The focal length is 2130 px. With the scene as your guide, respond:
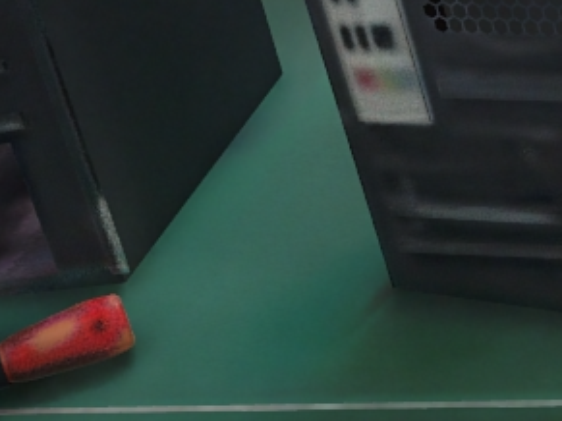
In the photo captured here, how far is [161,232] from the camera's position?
1.11m

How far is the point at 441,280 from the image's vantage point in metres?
0.97

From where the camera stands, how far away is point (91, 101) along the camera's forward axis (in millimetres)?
1054

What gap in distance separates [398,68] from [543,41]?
0.255 ft

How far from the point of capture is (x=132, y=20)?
1096 millimetres

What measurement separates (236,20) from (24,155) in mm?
207

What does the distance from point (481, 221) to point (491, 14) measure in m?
0.11

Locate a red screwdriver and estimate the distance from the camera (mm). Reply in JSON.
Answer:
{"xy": [58, 335], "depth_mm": 985}

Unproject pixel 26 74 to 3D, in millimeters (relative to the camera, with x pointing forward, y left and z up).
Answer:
(1024, 123, 66)

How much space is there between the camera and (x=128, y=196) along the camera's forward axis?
1.08 metres

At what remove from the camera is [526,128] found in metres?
0.89

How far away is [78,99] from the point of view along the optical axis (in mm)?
1042

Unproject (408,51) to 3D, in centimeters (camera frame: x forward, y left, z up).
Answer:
(90.6, -5.4, 6.7)

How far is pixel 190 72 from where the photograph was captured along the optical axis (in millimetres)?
1151
